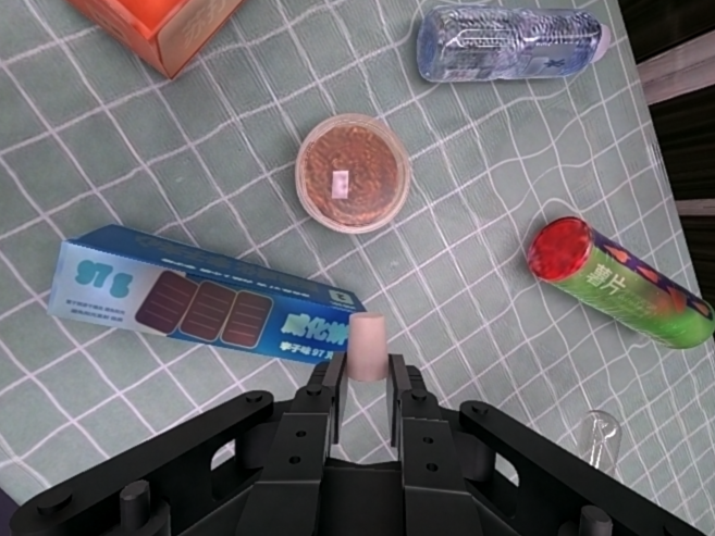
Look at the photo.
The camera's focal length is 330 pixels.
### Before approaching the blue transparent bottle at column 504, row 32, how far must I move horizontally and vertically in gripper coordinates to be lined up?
right: 4.1 inches, up: 8.7 inches

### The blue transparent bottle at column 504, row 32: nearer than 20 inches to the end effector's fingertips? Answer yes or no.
yes

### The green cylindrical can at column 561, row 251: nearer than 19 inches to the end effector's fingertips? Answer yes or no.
yes

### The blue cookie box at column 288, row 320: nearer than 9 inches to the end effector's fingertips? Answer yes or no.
yes

